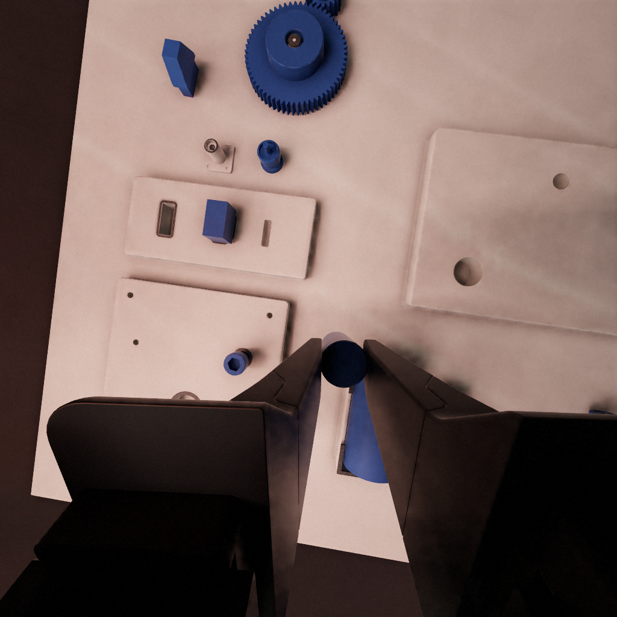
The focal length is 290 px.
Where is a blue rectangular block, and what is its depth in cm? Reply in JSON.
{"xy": [217, 215], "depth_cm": 16.7}
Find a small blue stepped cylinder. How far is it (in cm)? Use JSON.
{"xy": [273, 159], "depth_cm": 17.4}
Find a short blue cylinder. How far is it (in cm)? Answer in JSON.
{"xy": [349, 357], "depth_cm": 9.8}
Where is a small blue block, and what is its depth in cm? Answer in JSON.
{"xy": [183, 78], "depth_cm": 17.4}
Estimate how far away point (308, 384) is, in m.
0.070
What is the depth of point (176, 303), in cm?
18.5
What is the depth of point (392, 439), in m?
0.075
